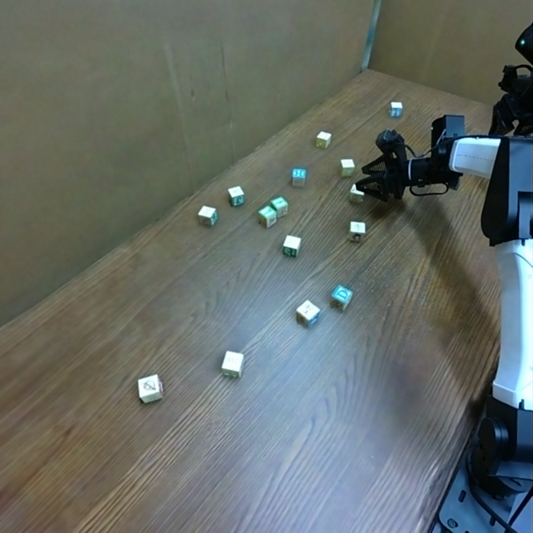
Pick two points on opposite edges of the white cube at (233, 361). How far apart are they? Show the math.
Real span ≈ 3.9 cm
Endpoints: (230, 376), (235, 353)
Span in pixels = √((235 − 230)² + (376 − 353)²) = 24 px
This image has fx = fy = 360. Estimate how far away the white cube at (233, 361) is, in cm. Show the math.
Distance from the camera = focal length × real span / span in pixels = 360 × 3.9 / 24 = 58.5 cm
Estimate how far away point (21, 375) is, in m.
0.609
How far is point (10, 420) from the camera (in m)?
0.564
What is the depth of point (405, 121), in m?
1.087
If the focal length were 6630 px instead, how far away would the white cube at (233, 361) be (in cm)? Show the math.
Distance from the camera = focal length × real span / span in pixels = 6630 × 3.9 / 24 = 1077.4 cm
